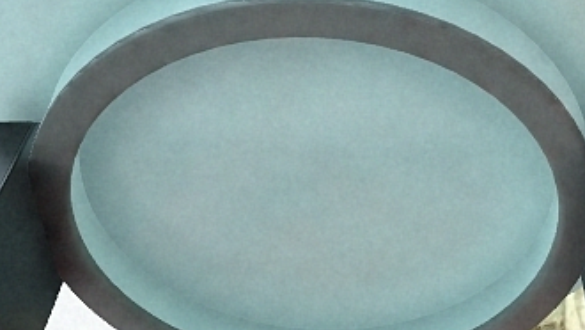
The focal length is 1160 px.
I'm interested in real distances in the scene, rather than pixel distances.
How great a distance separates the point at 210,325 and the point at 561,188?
0.170 ft

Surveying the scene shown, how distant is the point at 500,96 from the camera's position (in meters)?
0.116

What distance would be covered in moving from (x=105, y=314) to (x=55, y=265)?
0.40 inches

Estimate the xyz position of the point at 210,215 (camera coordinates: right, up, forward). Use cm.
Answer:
(-1.0, -0.6, 14.2)

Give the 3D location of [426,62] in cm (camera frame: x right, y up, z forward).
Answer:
(1.4, 1.1, 12.3)

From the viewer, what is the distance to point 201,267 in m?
0.149

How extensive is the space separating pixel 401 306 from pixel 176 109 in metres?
0.043

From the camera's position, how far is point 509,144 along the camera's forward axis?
0.428 feet

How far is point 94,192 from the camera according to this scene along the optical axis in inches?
5.55

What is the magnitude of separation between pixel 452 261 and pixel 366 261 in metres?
0.011

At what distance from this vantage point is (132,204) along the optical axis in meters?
0.142

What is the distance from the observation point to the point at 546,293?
0.452ft

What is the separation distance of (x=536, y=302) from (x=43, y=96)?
0.062m

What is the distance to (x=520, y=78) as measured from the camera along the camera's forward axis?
11.4 centimetres

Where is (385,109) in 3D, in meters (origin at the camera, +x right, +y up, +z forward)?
(0.010, 0.006, 0.128)

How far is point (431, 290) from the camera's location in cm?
15.0

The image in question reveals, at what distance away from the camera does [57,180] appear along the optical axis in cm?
13.0

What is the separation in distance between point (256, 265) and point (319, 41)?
0.037m
